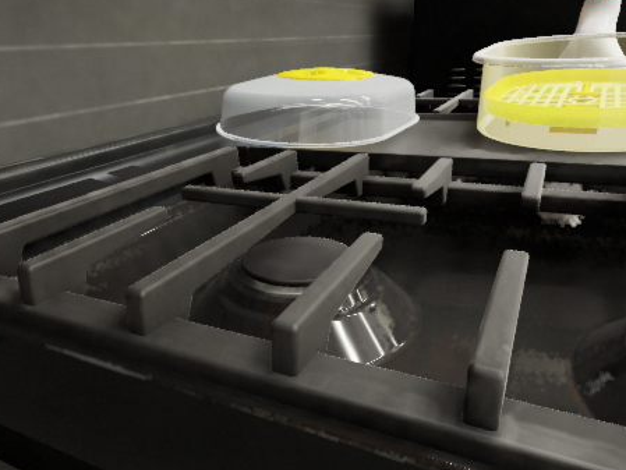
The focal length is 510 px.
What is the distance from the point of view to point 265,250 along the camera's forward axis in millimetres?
308

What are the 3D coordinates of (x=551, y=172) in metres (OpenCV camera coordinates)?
(0.153, -0.040, 0.346)

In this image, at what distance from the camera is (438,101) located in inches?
27.39

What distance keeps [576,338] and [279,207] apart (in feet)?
0.558

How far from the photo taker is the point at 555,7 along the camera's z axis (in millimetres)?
833

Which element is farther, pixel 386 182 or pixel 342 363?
pixel 386 182

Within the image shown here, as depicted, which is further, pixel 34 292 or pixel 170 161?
pixel 170 161

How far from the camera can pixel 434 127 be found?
53.5 cm

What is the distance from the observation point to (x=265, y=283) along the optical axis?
0.276 meters

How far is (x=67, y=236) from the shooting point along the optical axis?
292 millimetres

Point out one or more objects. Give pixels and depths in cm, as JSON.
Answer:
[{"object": "clear plastic steamer container", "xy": [614, 81], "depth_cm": 37.4}, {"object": "clear lid", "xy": [301, 116], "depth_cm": 41.3}]

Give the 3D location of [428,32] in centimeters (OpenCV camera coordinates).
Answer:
(19.5, -34.5, 91.5)

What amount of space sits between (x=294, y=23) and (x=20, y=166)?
0.483m

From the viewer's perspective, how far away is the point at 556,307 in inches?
12.16

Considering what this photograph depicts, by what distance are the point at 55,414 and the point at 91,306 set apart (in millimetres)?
50

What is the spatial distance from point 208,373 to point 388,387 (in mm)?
57

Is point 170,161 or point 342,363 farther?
point 170,161

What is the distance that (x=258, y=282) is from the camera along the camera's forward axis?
278 millimetres
